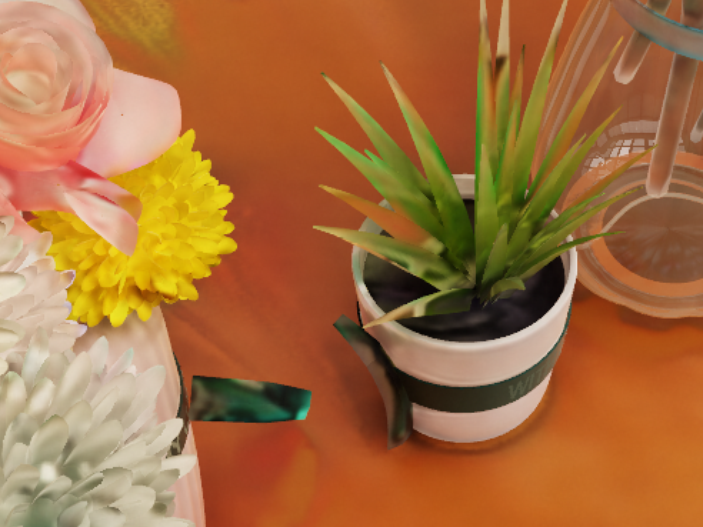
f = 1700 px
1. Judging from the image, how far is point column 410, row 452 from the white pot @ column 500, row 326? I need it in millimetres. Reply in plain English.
Approximately 51 mm.
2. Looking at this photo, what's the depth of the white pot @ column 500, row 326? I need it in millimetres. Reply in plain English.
The depth is 438 mm.
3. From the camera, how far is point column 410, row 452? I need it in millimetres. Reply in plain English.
Point column 410, row 452 sits about 468 mm away.
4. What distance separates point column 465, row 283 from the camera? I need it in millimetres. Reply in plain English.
I'd say 438 mm.
